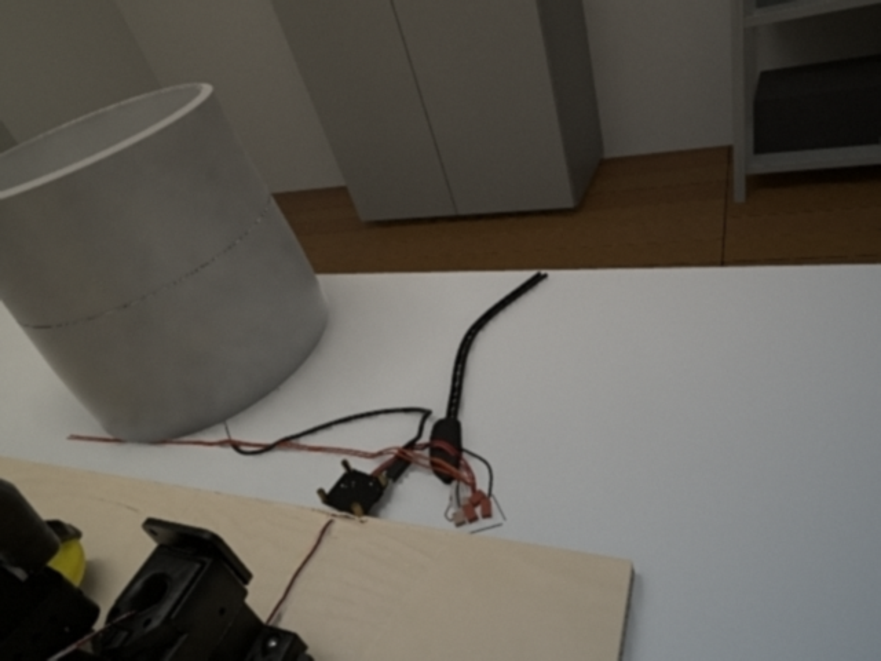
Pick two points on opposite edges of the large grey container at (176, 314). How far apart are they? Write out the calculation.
Real span ≈ 22.8 cm
Edge pixels: (26, 335), (273, 198)
Span in pixels = √((273 - 26)² + (335 - 198)²) = 282 px
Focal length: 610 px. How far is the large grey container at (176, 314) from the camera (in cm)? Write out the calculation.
Distance from the camera = focal length × real span / span in pixels = 610 × 22.8 / 282 = 49.3 cm
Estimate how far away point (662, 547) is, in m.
0.333
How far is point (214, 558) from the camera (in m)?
0.288
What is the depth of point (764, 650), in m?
0.281
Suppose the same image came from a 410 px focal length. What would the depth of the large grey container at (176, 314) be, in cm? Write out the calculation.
Distance from the camera = focal length × real span / span in pixels = 410 × 22.8 / 282 = 33.1 cm
